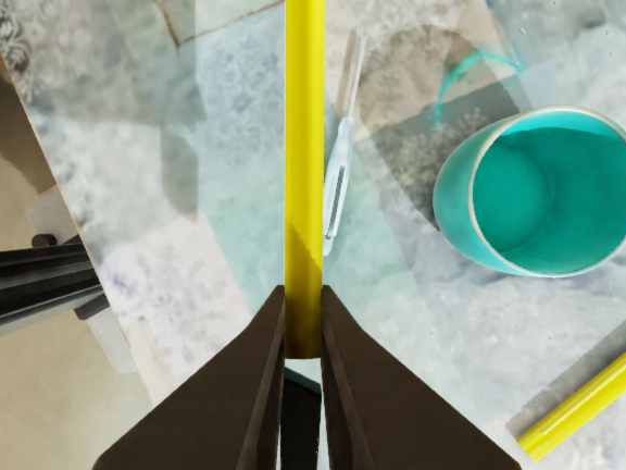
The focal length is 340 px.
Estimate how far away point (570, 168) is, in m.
0.175
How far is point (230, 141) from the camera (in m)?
0.200
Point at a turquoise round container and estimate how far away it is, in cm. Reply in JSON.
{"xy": [575, 210], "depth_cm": 17.5}
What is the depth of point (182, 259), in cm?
20.5
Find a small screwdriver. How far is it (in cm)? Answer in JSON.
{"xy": [340, 159], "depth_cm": 18.5}
